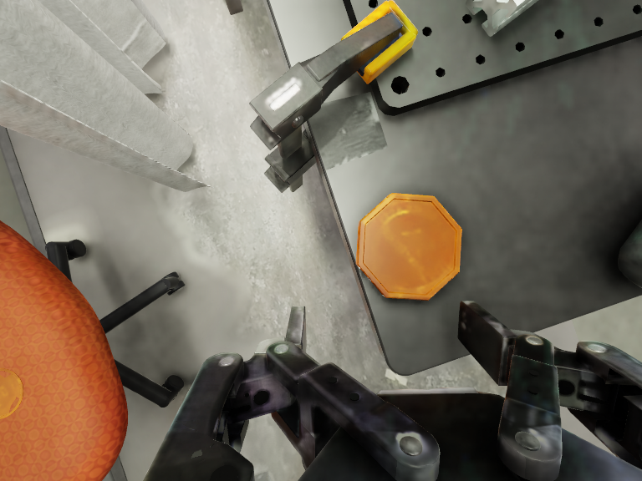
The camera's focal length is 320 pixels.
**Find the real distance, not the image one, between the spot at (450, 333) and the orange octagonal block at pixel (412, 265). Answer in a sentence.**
The straight-line distance between the spot at (450, 333) and the orange octagonal block at pixel (412, 265) is 5.2 centimeters.

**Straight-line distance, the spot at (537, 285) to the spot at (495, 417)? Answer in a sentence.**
The spot at (537, 285) and the spot at (495, 417) sit about 15.2 centimeters from each other.

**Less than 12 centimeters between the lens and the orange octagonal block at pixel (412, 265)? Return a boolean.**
false

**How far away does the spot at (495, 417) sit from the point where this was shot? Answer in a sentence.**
In this image, the depth of the spot at (495, 417) is roughly 8.4 centimeters.

